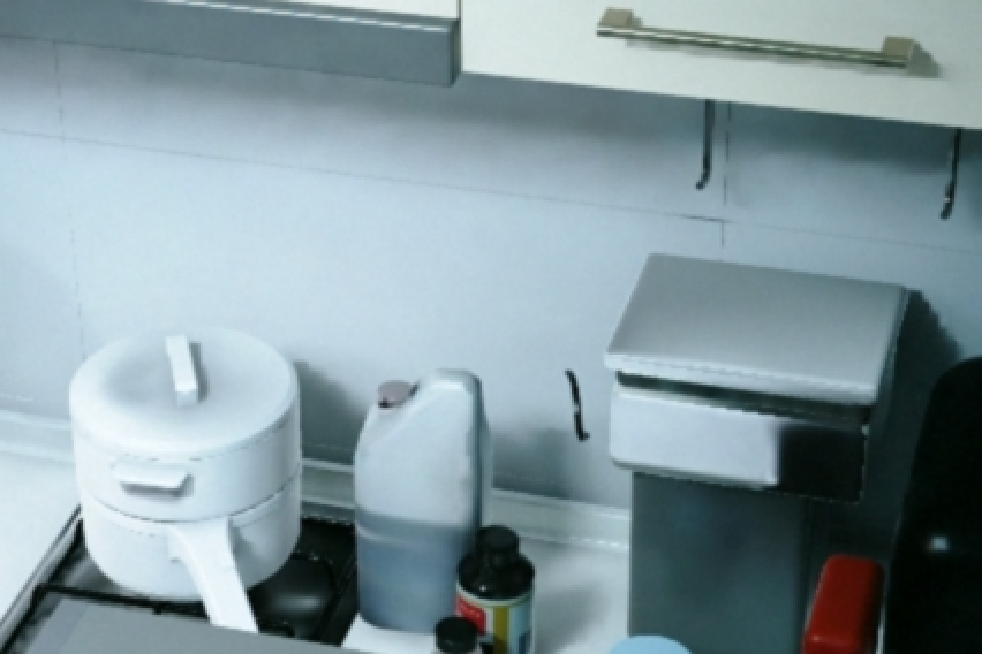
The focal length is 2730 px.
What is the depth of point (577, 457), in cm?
241.4
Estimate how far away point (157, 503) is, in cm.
224.9
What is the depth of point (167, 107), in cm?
236.5
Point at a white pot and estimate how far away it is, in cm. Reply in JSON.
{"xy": [148, 535], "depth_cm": 227.1}
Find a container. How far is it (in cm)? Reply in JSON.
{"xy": [434, 464], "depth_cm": 223.4}
